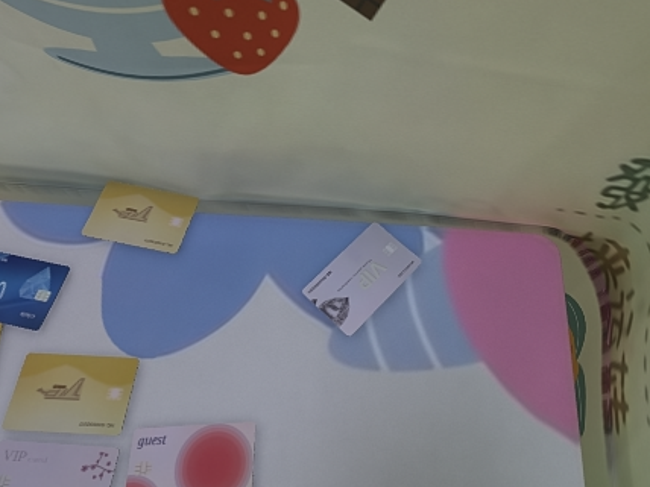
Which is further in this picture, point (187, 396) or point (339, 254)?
point (339, 254)

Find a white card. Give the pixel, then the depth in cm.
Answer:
(190,469), 36.0 cm

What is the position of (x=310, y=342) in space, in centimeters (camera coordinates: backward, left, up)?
(-38.9, 1.0, -7.6)

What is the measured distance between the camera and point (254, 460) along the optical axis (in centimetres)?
35.9

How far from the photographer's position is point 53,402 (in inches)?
15.36

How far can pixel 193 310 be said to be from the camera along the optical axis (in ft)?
1.345

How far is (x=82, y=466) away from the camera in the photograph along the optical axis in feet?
1.212

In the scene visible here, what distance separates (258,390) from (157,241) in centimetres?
15.3

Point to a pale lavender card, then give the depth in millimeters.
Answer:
(340, 289), 401 millimeters

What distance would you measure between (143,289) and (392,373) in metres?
0.210

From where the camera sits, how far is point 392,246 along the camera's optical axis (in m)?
0.411

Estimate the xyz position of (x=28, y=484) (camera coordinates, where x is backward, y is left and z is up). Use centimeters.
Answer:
(-36.9, 19.9, -16.4)

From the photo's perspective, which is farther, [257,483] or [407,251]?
[407,251]

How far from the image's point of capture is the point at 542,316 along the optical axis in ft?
1.231

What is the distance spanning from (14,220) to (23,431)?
17.8 cm

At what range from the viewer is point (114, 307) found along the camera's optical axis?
1.372 ft

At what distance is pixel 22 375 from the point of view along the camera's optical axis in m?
0.401

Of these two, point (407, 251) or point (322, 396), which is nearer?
point (322, 396)

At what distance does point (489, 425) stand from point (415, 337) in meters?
0.082
